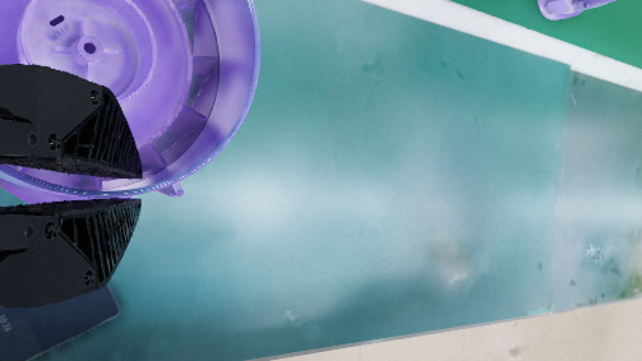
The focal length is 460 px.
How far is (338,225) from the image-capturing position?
52.1 centimetres

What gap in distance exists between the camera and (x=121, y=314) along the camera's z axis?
407 millimetres

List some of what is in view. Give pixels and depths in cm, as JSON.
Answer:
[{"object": "purple ring", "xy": [225, 117], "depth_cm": 20.7}, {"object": "purple housing", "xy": [558, 5], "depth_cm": 66.8}]

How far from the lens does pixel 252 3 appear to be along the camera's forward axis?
18.9cm

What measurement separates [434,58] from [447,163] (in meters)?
0.137

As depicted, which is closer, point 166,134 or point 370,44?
point 166,134

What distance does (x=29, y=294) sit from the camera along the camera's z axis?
114 mm

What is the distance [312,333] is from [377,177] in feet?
0.637

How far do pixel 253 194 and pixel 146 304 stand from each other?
143 millimetres

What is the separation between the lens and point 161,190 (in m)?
0.201

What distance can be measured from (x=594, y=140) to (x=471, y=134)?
303 mm

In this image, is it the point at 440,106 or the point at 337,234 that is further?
the point at 440,106

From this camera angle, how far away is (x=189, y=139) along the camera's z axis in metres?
0.237

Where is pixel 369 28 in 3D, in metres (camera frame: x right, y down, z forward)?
(0.055, -0.173, 0.524)

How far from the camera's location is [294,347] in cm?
50.1

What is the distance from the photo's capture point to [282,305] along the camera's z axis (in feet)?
1.609

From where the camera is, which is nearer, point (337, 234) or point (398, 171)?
point (337, 234)

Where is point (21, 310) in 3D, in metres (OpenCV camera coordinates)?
(-0.236, 0.103, 0.359)
